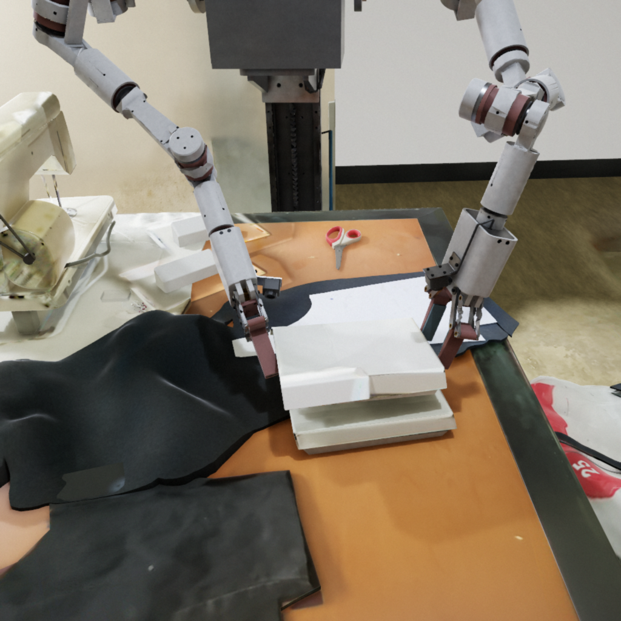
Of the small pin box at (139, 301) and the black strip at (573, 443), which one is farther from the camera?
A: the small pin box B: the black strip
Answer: A
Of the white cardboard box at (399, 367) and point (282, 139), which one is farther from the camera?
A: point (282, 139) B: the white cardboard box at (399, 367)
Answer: A
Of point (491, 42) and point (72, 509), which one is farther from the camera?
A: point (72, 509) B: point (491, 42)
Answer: B
